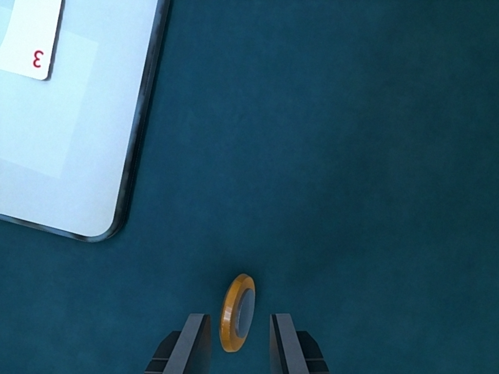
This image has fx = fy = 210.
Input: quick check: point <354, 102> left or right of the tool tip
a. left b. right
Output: b
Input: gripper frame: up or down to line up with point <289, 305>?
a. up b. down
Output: b
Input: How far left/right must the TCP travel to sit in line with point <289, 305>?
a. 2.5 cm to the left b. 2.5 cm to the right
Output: b
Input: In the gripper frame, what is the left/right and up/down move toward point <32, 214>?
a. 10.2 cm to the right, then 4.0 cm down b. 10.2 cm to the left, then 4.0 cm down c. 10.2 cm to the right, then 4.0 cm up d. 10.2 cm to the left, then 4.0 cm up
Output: d
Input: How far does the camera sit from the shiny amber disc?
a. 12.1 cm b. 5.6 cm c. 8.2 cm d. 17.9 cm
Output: c
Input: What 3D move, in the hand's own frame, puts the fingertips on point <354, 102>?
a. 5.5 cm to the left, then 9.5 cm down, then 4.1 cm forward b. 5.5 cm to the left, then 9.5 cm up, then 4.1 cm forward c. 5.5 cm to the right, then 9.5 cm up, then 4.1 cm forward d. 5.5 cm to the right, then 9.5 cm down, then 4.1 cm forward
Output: c
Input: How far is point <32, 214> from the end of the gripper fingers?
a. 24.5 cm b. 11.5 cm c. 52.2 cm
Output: b
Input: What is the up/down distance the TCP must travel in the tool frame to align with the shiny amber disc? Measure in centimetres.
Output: 0.7 cm up
